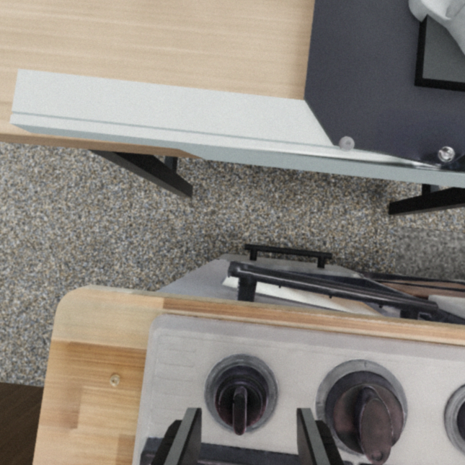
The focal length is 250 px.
From the wrist cam's point of view, where is the black handle near x=255, y=248 relative to the gripper's aim, horizontally and vertically?

4 millimeters to the right and 71 millimeters up, roughly.

Is the knob near x=231, y=388 right of the gripper or left of it?

I'd say left.

How much reach is still needed along the approach axis to get level with the black handle near x=255, y=248?

443 millimeters more.

whats the distance to the point at x=261, y=26 from the gripper fingers

The fingertips are 269 millimeters from the point at x=261, y=26.

